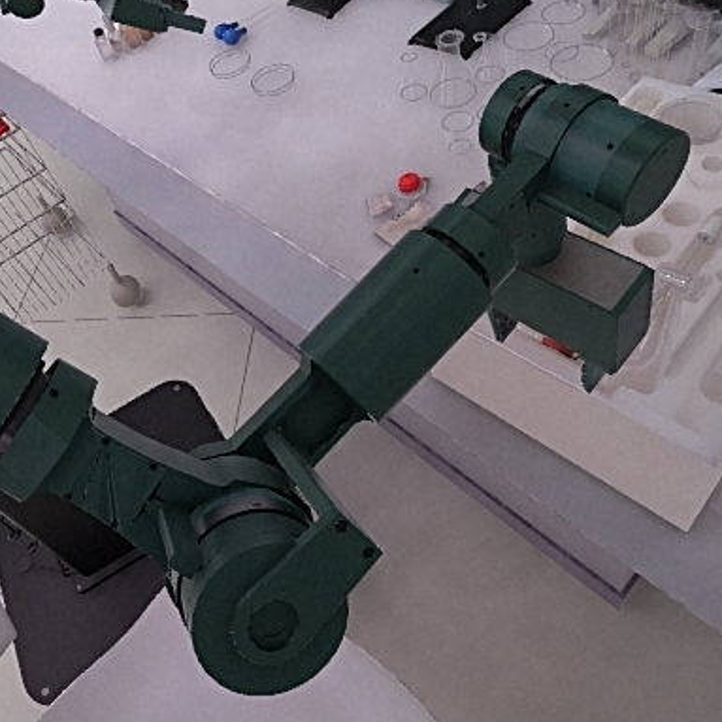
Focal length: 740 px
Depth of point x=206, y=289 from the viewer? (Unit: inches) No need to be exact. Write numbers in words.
eighty-three inches

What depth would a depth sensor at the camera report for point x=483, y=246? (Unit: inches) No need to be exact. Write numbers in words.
fifteen inches

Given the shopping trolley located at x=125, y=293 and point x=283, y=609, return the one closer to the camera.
point x=283, y=609

